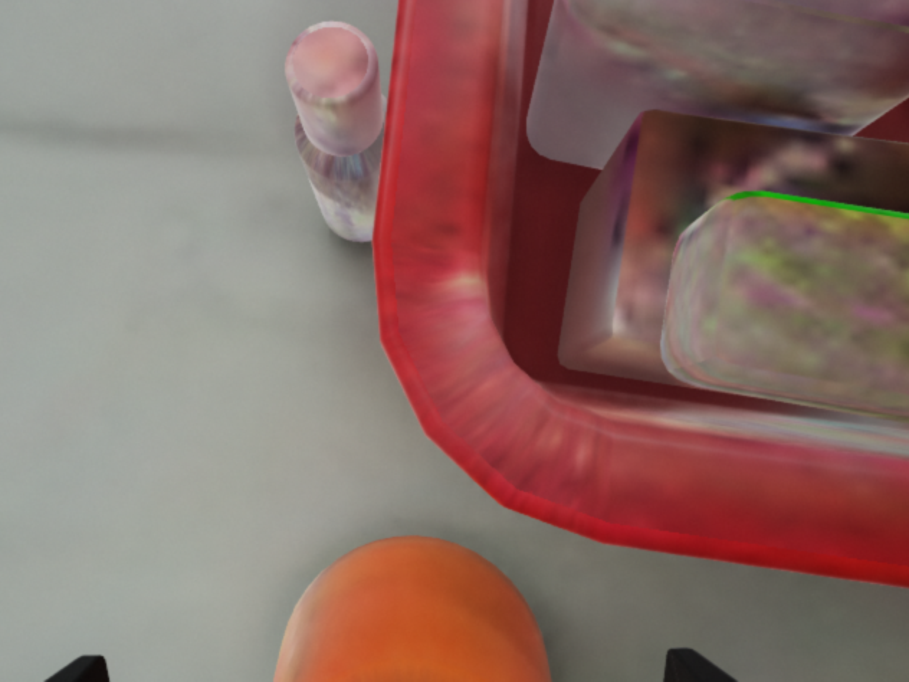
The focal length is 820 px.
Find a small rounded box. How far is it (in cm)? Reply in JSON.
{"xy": [796, 335], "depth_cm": 11.1}
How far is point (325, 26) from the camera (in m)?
0.133
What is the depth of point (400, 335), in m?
0.117
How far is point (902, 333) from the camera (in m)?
0.110
